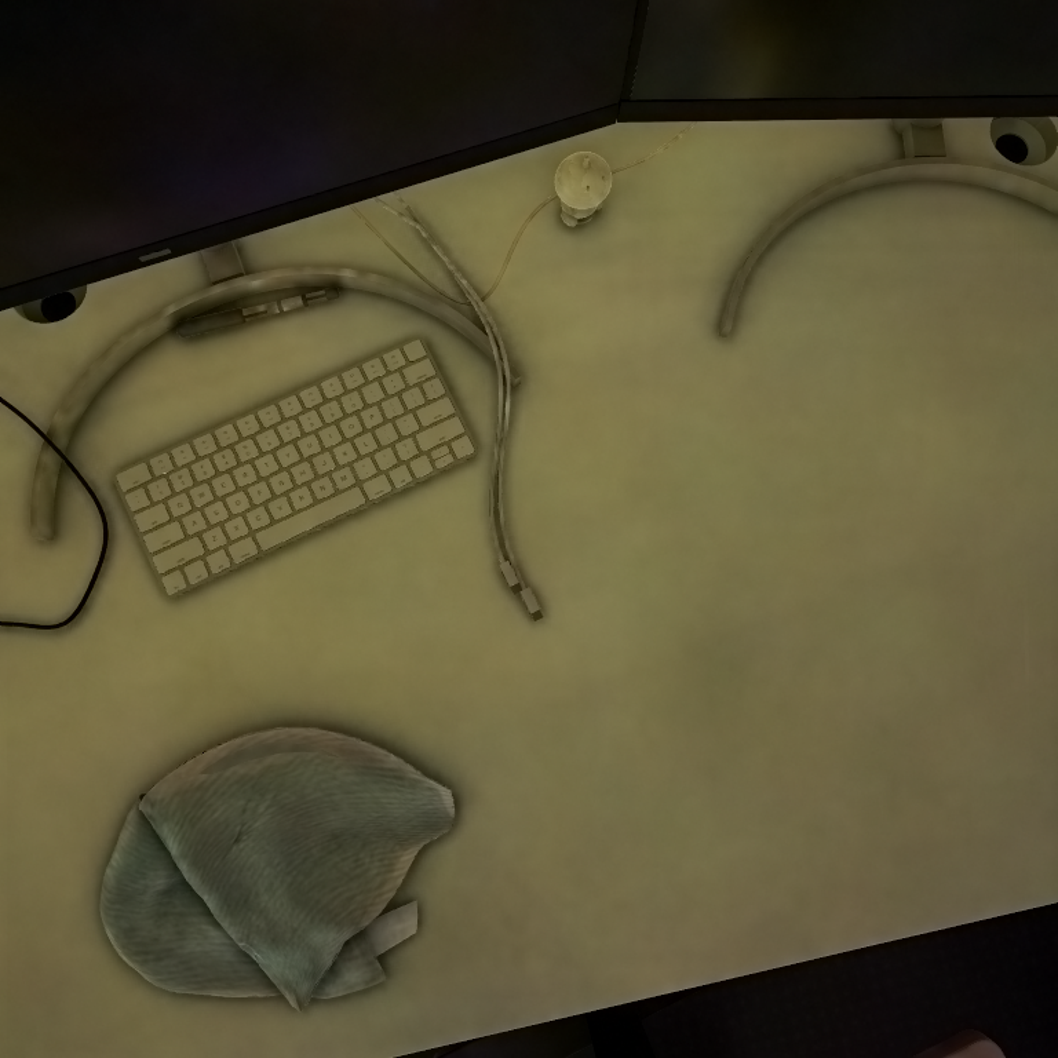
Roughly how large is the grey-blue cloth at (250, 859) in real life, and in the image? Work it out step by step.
Real span ≈ 22.9 cm
Edge pixels: (126, 817), (417, 917)
Span in the image = √((417 − 126)² + (917 − 817)²) = 308 px
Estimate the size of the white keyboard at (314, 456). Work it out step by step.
Real span ≈ 27.8 cm
Edge pixels: (139, 537), (450, 394)
Span in the image = √((450 − 139)² + (537 − 394)²) = 342 px
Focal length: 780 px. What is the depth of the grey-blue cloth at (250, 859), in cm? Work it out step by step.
Depth = focal length × real span / span in the image = 780 × 22.9 / 308 = 58.0 cm
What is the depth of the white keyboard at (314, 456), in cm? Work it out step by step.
Depth = focal length × real span / span in the image = 780 × 27.8 / 342 = 63.4 cm
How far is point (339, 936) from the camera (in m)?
0.56
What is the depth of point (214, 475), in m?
0.64
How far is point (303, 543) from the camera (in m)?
0.64
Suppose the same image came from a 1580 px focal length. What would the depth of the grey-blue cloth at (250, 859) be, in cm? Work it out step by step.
Depth = focal length × real span / span in the image = 1580 × 22.9 / 308 = 117.5 cm
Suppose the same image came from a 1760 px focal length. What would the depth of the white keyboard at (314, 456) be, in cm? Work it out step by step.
Depth = focal length × real span / span in the image = 1760 × 27.8 / 342 = 143.1 cm
